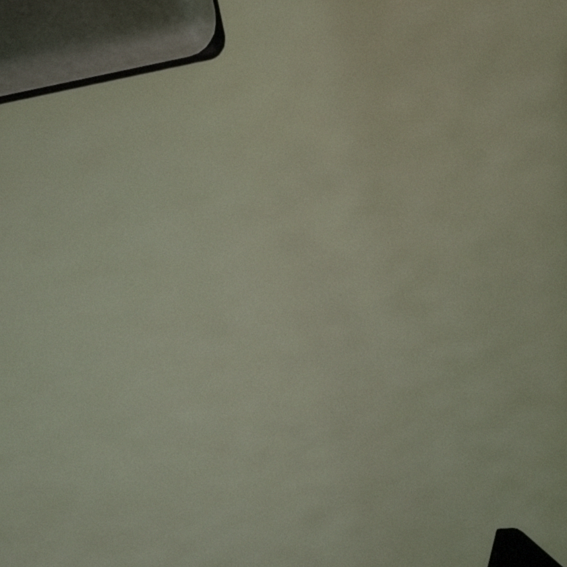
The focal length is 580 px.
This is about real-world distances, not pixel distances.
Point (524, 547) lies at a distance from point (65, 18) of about 65.1 cm.
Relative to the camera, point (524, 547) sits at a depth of 8.2 cm.
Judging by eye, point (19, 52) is 59.7 cm from the camera.
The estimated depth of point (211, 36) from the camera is 64.2 cm.
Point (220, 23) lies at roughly 69.6 cm from the camera.
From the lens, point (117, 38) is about 60.3 cm away.
